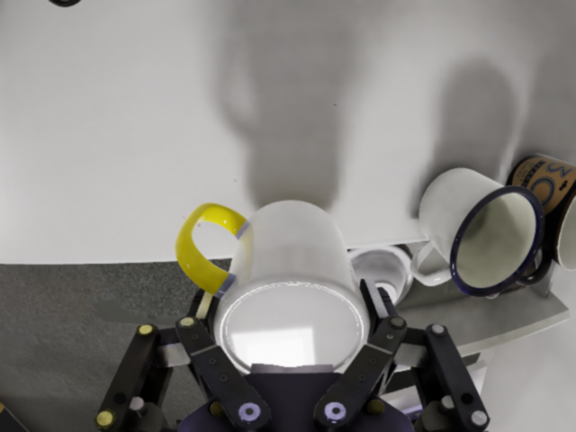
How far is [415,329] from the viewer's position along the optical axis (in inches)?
4.86

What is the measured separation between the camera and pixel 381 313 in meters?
0.131

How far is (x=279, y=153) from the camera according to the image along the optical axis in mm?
241

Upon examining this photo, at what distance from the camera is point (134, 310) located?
4.737 ft

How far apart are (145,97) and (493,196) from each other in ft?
0.913

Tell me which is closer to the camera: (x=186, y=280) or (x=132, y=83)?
(x=132, y=83)

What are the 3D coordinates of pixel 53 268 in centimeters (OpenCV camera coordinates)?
(-137.8, 31.0, 136.4)

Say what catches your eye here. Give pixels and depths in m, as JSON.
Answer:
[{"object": "white mug", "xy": [297, 301], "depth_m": 0.133}]

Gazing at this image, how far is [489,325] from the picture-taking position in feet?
1.490

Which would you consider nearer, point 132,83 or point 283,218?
point 283,218

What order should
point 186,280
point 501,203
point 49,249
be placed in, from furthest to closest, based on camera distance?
point 186,280 → point 49,249 → point 501,203

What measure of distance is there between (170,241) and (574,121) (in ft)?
1.515

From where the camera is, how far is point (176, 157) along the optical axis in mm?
242

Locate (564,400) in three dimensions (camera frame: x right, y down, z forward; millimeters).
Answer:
(1276, 852, 757)

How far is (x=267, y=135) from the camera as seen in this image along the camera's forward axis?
0.236m

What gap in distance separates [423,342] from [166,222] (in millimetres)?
235

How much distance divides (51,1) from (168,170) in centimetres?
22.4

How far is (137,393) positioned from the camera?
0.284 ft
